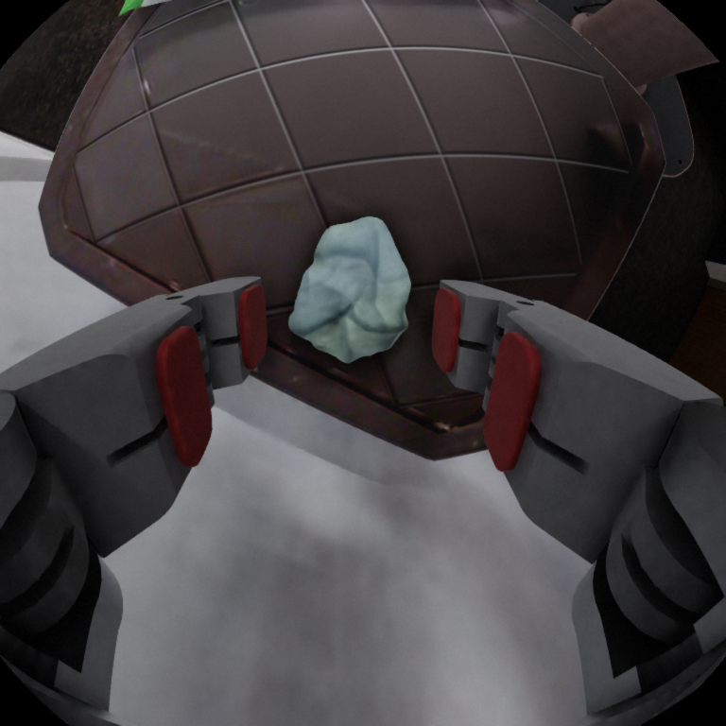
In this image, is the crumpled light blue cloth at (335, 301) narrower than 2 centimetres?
No
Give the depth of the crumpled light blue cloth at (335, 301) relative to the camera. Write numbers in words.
Fourteen centimetres
